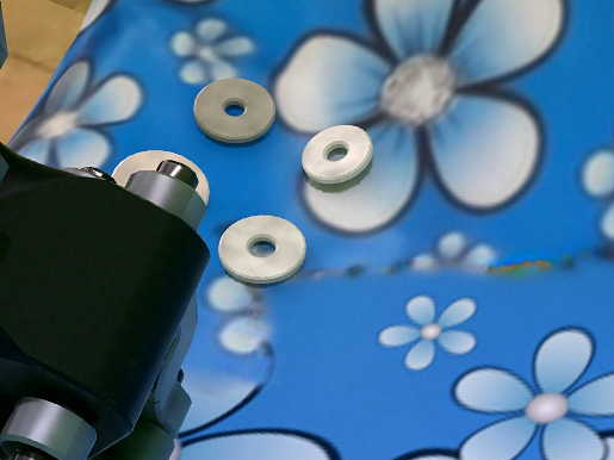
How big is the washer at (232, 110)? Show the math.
Physical size: about 1.6 cm
Opposite edges: (193, 110), (275, 110)
Size in pixels = 275 - 193 = 82 px
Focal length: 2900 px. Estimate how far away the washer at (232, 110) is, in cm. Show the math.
Depth = focal length * physical size / size in pixels = 2900 * 1.6 / 82 = 56.6 cm
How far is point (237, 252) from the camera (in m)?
0.54
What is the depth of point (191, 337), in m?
0.37
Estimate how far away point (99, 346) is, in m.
0.32
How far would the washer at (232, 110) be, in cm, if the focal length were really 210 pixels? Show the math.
Depth = focal length * physical size / size in pixels = 210 * 1.6 / 82 = 4.1 cm
